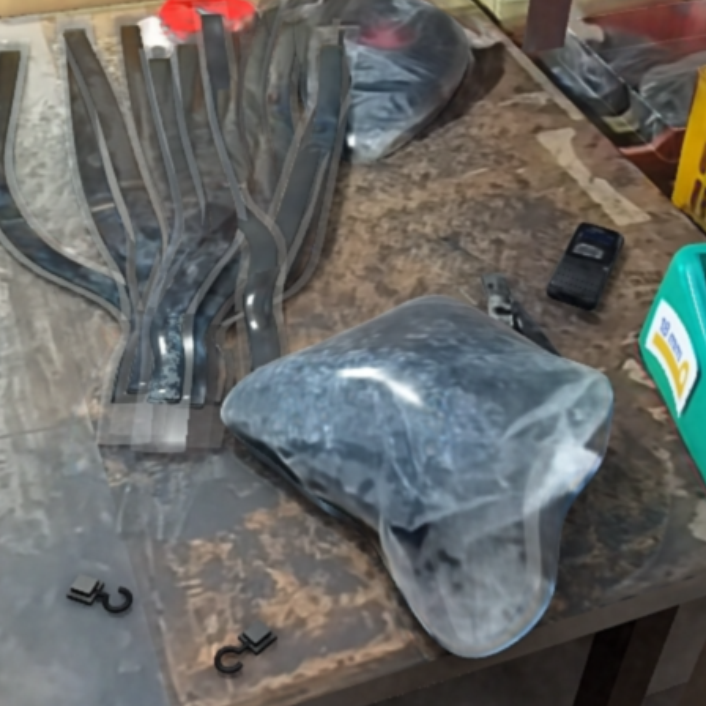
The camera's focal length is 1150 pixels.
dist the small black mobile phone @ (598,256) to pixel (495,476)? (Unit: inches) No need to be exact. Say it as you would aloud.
Fourteen inches.

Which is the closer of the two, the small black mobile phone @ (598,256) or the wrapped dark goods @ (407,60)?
The small black mobile phone.

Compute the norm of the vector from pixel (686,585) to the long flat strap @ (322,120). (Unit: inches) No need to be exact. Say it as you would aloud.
Twenty-four inches.

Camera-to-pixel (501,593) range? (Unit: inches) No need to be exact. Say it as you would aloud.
Twenty-nine inches.

